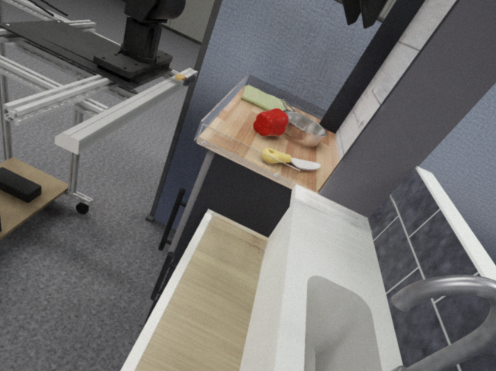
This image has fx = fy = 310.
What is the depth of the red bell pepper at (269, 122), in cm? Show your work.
True span: about 6.2 cm
Opposite edges: (253, 123), (288, 121)
Span in the image = sqrt((288 - 253)^2 + (123 - 121)^2) = 35 px
Depth = focal length * true span / span in the image = 310 * 6.2 / 35 = 54.9 cm
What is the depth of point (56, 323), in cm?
77.9
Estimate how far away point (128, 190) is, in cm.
125.7
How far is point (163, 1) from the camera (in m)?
0.484
